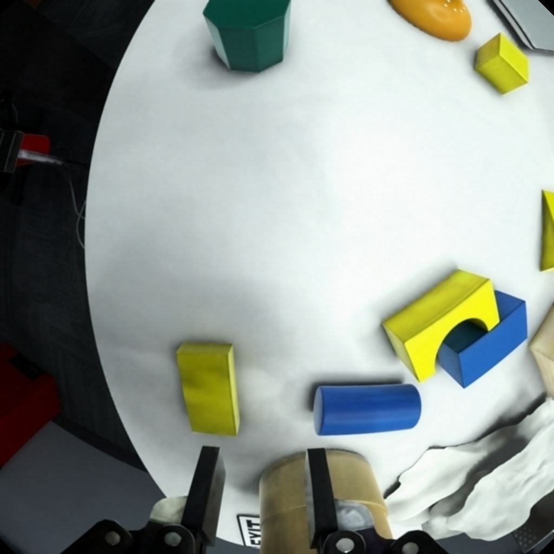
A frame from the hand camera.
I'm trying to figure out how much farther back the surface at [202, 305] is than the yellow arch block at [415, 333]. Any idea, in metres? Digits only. 0.028
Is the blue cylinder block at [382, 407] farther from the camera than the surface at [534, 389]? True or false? False
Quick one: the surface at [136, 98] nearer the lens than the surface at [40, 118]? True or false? True
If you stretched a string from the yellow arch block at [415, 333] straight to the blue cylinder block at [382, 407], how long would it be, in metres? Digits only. 0.047
